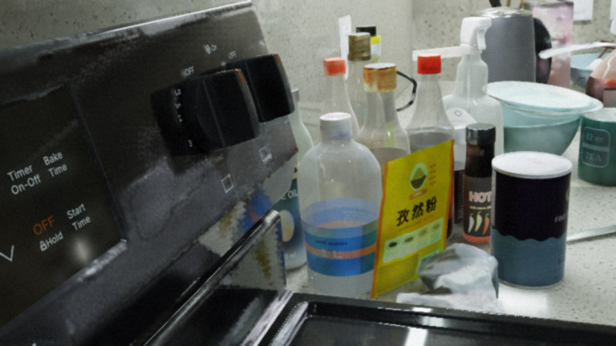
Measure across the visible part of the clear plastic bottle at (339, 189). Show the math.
Physical span ≈ 20.8 cm
Edge pixels: (336, 113), (344, 296)
Span in the image = √((344 - 336)² + (296 - 113)²) = 183 px
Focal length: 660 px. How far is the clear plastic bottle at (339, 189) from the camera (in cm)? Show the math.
Distance from the camera = focal length · physical span / span in the image = 660 · 20.8 / 183 = 75.0 cm
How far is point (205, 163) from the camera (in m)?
0.449
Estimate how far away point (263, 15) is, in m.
0.867
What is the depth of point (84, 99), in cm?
35.0
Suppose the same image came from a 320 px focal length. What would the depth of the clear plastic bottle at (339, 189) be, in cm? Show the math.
Distance from the camera = focal length · physical span / span in the image = 320 · 20.8 / 183 = 36.4 cm
